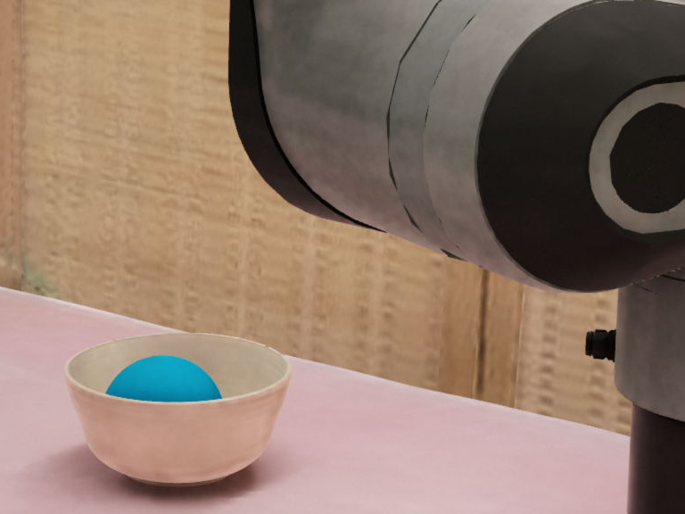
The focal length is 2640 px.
Distance from the beige bowl at column 129, row 431 to point column 16, row 433? Report lengths in meters.
=> 0.13 metres
Distance from point column 290, row 472 to point column 578, row 290? Report lengths in meters.
=> 0.60 metres
Distance from point column 589, row 272 to point column 561, row 398? Report lengths in meters.
=> 1.02 metres
Distance from point column 71, row 264 to point column 115, row 35? Report lengths in meters.
=> 0.19 metres
